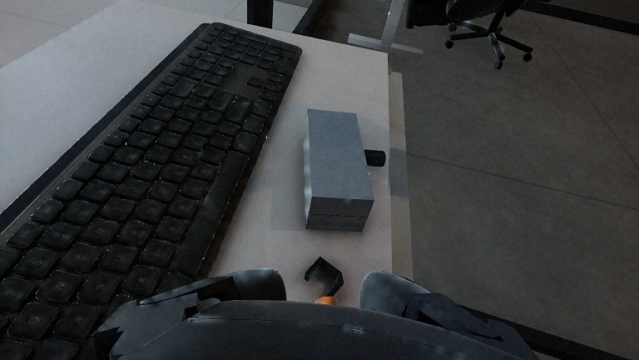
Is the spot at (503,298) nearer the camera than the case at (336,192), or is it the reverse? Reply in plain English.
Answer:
Between the spot at (503,298) and the case at (336,192), the one closer to the camera is the case at (336,192).
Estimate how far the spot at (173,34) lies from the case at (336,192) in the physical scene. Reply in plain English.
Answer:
The case at (336,192) and the spot at (173,34) sit about 13.7 inches from each other.
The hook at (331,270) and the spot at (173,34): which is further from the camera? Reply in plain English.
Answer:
Looking at the hook at (331,270) and the spot at (173,34), the one further back is the spot at (173,34).
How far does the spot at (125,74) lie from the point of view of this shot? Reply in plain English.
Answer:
From the viewpoint of this photo, the spot at (125,74) is 14.5 inches away.
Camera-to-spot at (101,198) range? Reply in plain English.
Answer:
The range from the camera to the spot at (101,198) is 9.1 inches.
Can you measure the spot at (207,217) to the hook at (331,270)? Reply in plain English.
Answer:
The real-world distance between the spot at (207,217) and the hook at (331,270) is approximately 3.7 inches.
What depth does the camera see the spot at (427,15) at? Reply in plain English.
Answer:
The estimated depth of the spot at (427,15) from the camera is 9.8 inches.
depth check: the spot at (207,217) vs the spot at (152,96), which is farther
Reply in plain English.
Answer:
As for the spot at (207,217) and the spot at (152,96), the farther away is the spot at (152,96).
